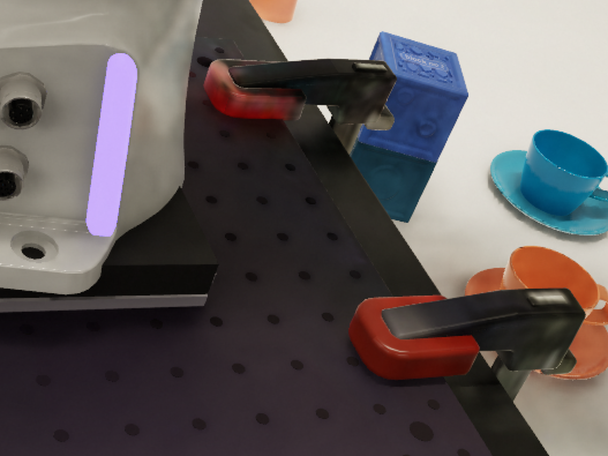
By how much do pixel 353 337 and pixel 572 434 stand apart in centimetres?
25.8

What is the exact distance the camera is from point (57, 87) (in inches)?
16.41

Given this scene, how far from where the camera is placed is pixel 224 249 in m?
0.534

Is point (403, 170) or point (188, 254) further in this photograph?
point (403, 170)

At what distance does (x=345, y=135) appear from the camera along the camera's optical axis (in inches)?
26.83

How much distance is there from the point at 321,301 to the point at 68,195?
12.9 centimetres

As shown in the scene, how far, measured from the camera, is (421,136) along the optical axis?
2.590ft

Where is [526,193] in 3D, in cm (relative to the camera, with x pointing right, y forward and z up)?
(15.9, 90.1, 2.5)

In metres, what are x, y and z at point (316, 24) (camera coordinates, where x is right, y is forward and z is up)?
(0.010, 1.025, 0.166)

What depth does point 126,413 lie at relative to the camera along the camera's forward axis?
44.3 centimetres

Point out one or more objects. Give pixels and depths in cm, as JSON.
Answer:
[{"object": "blue mug", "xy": [569, 177], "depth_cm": 87.1}]

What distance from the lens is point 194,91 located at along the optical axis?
2.058ft

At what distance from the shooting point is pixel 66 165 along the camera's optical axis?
17.26 inches

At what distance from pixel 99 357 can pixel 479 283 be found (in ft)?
1.256

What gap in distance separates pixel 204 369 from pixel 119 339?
34 millimetres

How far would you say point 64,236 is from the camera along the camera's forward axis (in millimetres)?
450

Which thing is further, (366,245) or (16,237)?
(366,245)
